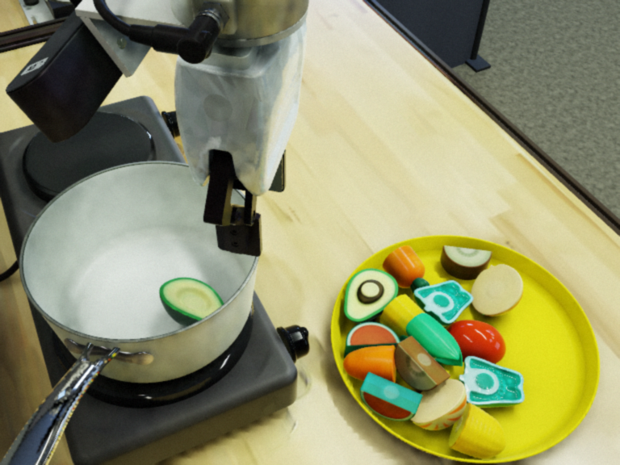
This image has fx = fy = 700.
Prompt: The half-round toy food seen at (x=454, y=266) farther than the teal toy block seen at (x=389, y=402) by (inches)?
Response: 4.5

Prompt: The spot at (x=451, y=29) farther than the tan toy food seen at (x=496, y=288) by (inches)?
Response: 57.5

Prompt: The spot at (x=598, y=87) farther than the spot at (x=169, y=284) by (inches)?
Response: 64.3

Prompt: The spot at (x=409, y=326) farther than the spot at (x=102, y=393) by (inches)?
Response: 3.5

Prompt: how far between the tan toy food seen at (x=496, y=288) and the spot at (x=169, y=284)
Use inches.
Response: 12.5

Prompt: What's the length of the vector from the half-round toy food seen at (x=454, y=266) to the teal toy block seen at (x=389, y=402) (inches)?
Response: 7.0

